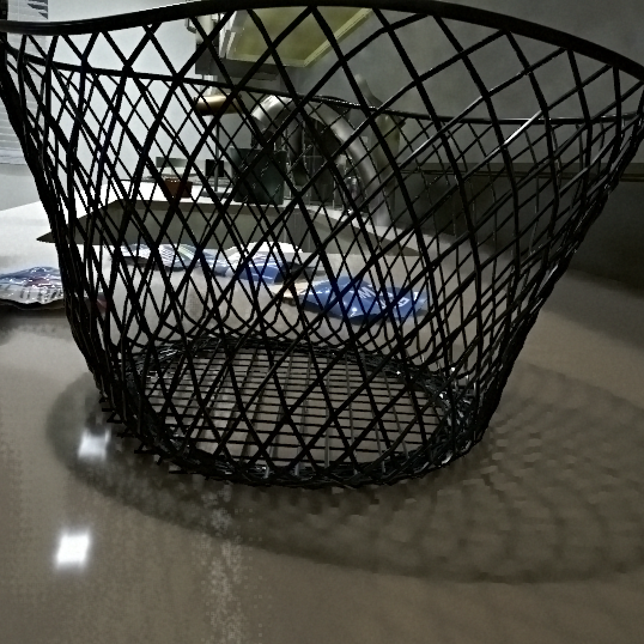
Tell me the distance between pixel x=527, y=553 and the black mesh basket at x=141, y=418. Report lengths in centimetres.
Answer:
Approximately 9.6 cm.
What is the direct line distance between pixel x=419, y=570 and pixel x=140, y=363 in centimetres?
Answer:
Around 14.6 cm, point to point.
Determine whether the black mesh basket at x=141, y=418 is positioned farther from the camera than pixel x=412, y=44. (Y/N)
Answer:
N
What's the camera depth reading for pixel x=419, y=570 in centimetres?
Answer:
Its depth is about 12.5 cm.
Which has the lower depth value, pixel x=70, y=335 or pixel x=140, y=363?
Answer:
The closer one is pixel x=140, y=363.
Would you say pixel x=139, y=559 sits under 20 cm away from the camera? (Y/N)
Answer:
Y
For this image, determine the depth of pixel x=557, y=372. Report lengths in centimetres.
Answer:
I'd estimate 25.8 cm.
